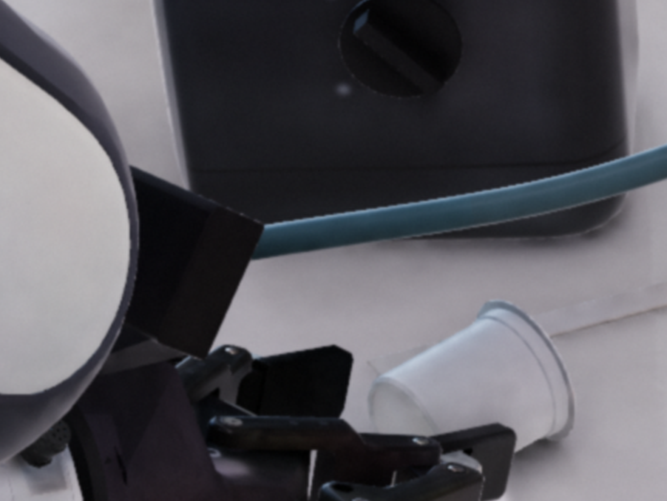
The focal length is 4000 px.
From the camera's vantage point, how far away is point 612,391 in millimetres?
1193

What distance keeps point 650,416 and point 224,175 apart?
0.164 meters

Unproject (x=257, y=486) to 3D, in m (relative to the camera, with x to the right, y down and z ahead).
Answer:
(-0.020, 0.061, 1.043)

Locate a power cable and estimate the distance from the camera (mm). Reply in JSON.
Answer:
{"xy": [371, 220], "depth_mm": 1054}

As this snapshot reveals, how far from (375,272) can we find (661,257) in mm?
90

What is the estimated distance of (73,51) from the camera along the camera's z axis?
4.549ft

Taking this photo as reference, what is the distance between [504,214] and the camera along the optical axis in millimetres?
1040

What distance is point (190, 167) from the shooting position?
4.117 ft

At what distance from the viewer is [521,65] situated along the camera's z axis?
1218 millimetres

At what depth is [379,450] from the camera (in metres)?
1.080

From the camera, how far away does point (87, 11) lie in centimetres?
140.9

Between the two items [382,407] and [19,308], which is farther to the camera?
[382,407]

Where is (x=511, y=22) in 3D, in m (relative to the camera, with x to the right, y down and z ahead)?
(0.054, -0.069, 1.209)

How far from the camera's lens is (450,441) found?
110.3 cm

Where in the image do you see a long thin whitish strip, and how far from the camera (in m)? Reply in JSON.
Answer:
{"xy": [581, 316], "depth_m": 1.223}

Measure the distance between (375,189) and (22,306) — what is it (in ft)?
1.359

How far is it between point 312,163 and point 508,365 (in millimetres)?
129

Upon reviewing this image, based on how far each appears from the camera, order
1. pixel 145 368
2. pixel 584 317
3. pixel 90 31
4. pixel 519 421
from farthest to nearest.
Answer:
pixel 90 31 > pixel 584 317 > pixel 519 421 > pixel 145 368

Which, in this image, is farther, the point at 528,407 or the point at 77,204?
the point at 528,407
